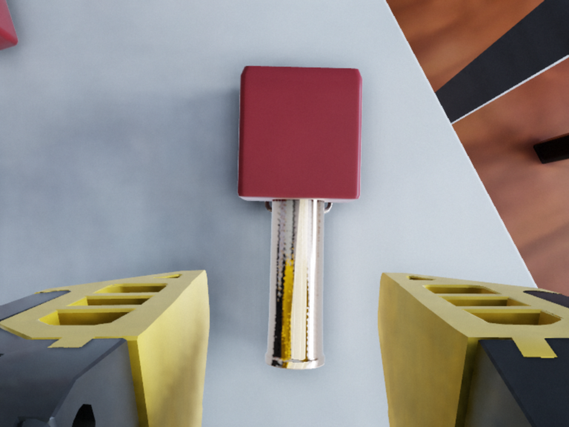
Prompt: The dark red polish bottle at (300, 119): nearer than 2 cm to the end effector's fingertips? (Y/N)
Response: N

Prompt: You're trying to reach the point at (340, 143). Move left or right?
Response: right

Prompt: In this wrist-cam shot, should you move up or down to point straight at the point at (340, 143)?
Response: up

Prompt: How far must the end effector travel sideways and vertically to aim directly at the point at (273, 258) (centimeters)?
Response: left: 0.5, then up: 0.2

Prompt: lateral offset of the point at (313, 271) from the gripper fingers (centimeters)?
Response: right: 0.5

